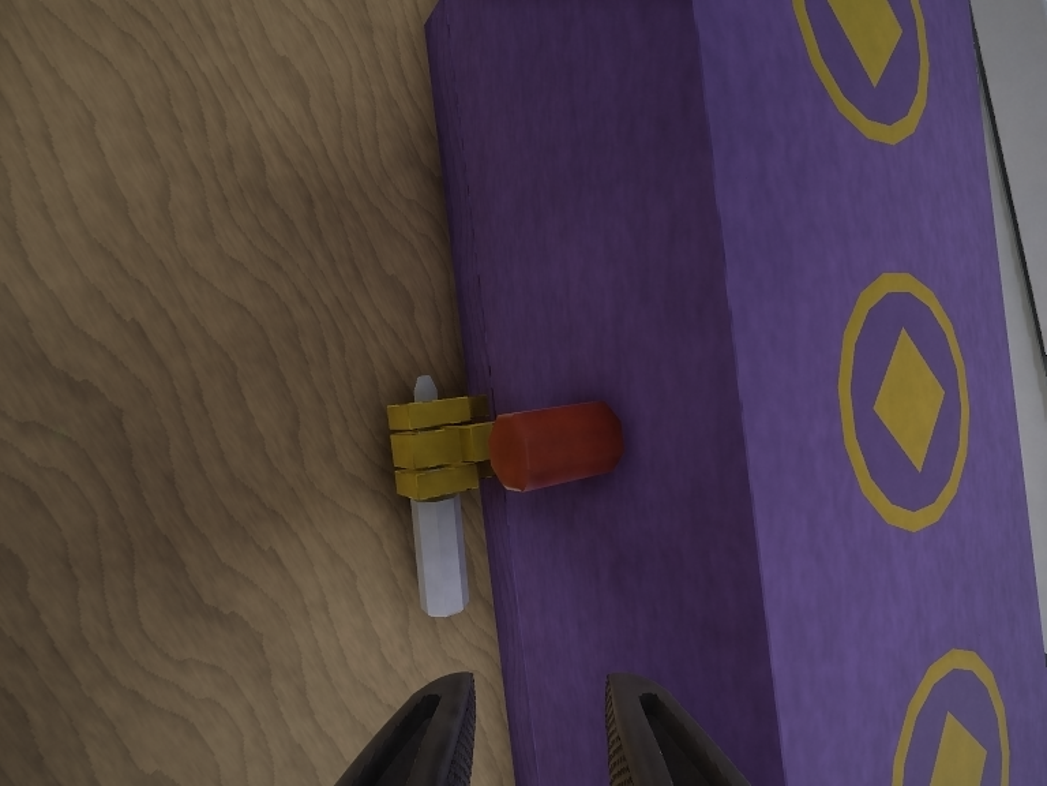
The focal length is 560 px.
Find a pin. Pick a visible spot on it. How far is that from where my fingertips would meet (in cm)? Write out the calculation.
Where the fingertips would meet: at (539, 710), depth ≈ 8.8 cm
Pin: at (449, 576), depth ≈ 14.6 cm
Ahead = object depth - fingertip depth = 14.6 - 8.8 = 5.8 cm
Right of the fingertips ≈ -2.2 cm
Down from the fingertips ≈ -0.2 cm
Total distance = √(ahead² + right² + down²) = √(5.8² + (-2.2)² + (-0.2)²) = 6.2 cm
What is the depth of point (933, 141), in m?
0.132
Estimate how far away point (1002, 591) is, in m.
0.137
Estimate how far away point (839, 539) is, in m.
0.102
